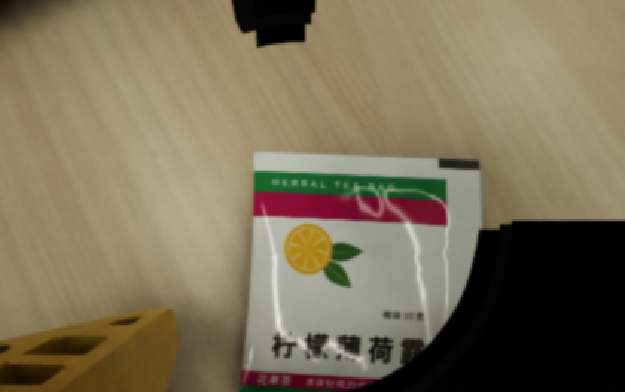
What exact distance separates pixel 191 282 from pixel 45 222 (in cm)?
5.0

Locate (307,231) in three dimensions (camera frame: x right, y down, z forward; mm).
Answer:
(-2, 10, 111)

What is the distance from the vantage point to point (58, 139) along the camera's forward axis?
0.123 m

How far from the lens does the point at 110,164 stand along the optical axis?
122 mm

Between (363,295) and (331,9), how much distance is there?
94 millimetres

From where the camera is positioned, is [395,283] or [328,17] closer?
[395,283]

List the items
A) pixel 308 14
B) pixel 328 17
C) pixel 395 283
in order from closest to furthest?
pixel 308 14 < pixel 395 283 < pixel 328 17

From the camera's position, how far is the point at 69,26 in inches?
5.13

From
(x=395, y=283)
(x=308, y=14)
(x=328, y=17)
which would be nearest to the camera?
(x=308, y=14)

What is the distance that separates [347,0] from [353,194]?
6.7 centimetres

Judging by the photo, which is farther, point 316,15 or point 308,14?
point 316,15

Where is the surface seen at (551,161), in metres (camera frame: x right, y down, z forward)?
(0.075, -0.011, 0.122)

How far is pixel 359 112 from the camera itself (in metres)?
0.125

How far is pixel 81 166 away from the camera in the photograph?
0.122 m

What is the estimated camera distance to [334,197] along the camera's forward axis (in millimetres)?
116

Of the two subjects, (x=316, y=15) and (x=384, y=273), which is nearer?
(x=384, y=273)

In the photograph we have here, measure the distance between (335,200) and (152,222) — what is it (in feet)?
0.188

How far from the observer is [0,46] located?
0.129 m

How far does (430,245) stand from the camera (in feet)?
0.371

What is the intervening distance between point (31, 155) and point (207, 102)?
5.9 cm

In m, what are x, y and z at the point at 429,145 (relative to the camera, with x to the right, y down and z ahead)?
(0.037, -0.016, 0.123)

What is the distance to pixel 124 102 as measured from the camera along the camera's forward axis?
12.6cm

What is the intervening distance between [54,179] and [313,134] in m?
0.084
